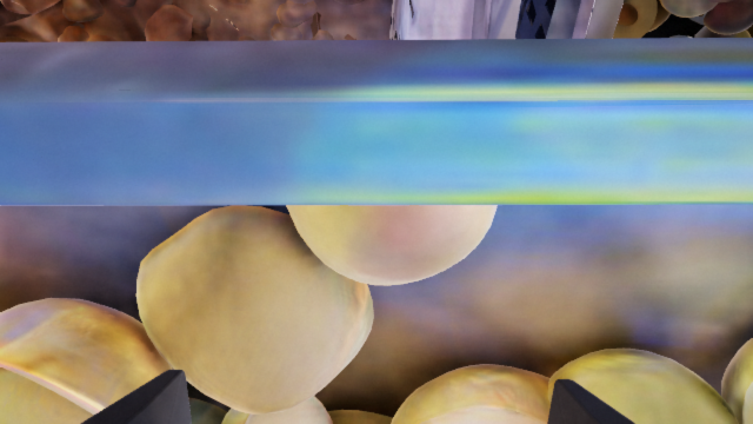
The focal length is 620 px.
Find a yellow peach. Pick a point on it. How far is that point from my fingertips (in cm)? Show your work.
Where the fingertips would meet: at (369, 402), depth ≈ 11.3 cm
Yellow peach: at (287, 340), depth ≈ 15.7 cm
Ahead = object depth − fingertip depth = 15.7 − 11.3 = 4.4 cm
Right of the fingertips ≈ -2.1 cm
Down from the fingertips ≈ -0.2 cm
Total distance = √(ahead² + right² + down²) = √(4.4² + (-2.1)² + (-0.2)²) = 4.9 cm
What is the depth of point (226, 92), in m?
0.087
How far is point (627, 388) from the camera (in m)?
0.175
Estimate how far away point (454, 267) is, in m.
0.181
